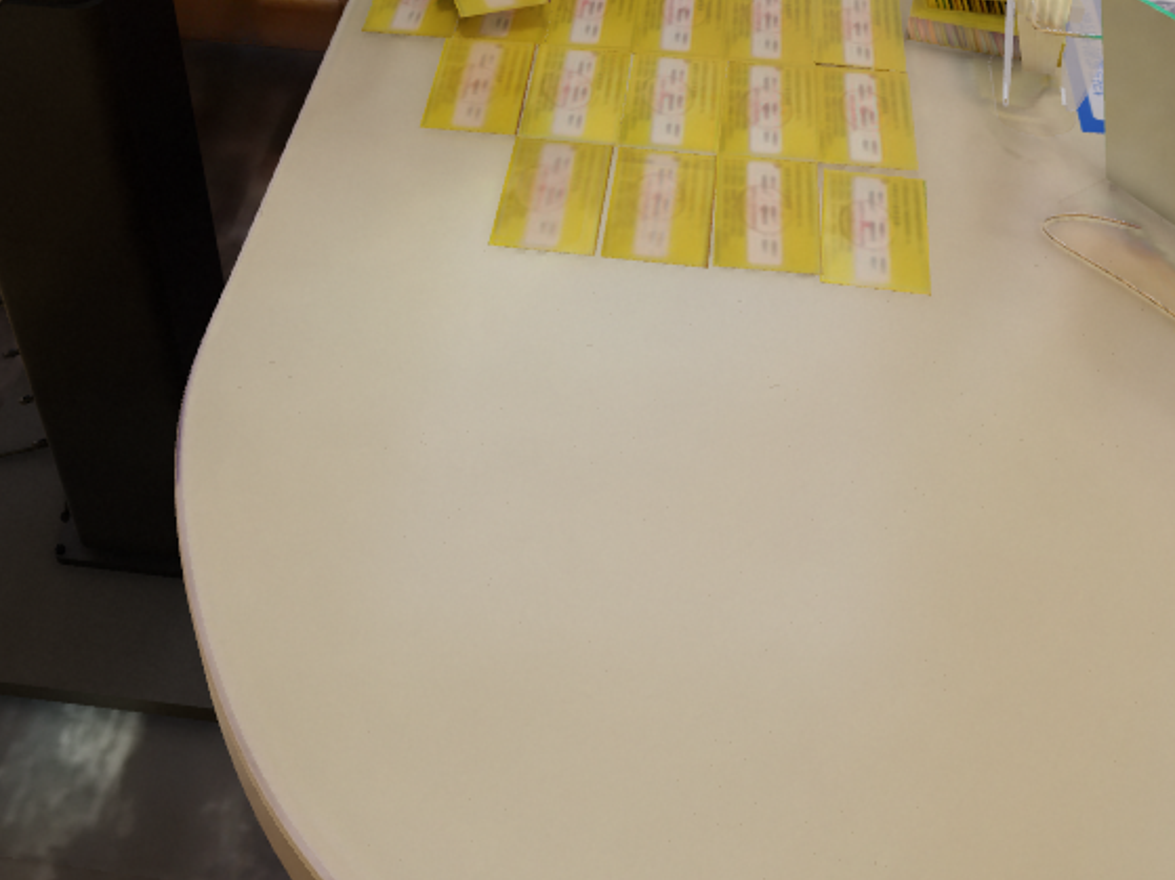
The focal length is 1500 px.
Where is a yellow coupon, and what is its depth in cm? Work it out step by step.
Position in the image: (673, 97)
Endpoints: (626, 99), (722, 109)
Apparent span = √((722 − 626)² + (109 − 99)²) = 97 px
Actual span ≈ 5.4 cm
Distance from the camera = focal length × actual span ÷ apparent span = 1500 × 5.4 ÷ 97 = 83.5 cm
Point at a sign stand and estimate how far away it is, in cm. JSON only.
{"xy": [1173, 95], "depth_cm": 68.9}
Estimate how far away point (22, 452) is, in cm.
171.4
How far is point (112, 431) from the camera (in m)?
1.474
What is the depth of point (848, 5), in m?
0.925
